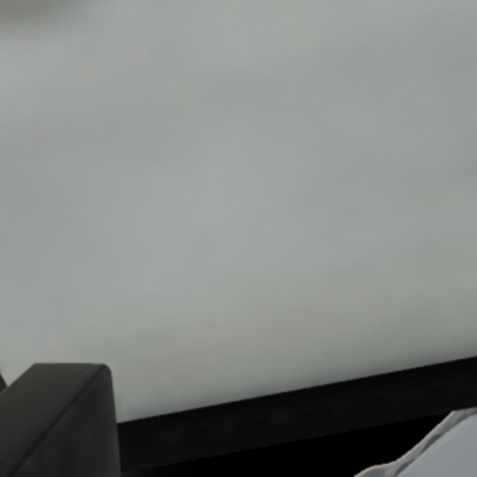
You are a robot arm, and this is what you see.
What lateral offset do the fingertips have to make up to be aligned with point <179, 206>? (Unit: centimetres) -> Left 4 cm
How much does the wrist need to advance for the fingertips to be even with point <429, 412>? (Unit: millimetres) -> 157 mm
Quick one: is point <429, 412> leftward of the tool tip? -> No
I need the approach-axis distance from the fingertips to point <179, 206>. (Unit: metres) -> 0.10 m
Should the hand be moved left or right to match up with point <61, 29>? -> Left
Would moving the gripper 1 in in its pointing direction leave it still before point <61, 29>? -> Yes
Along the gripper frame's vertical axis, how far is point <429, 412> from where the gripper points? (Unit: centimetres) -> Down 6 cm
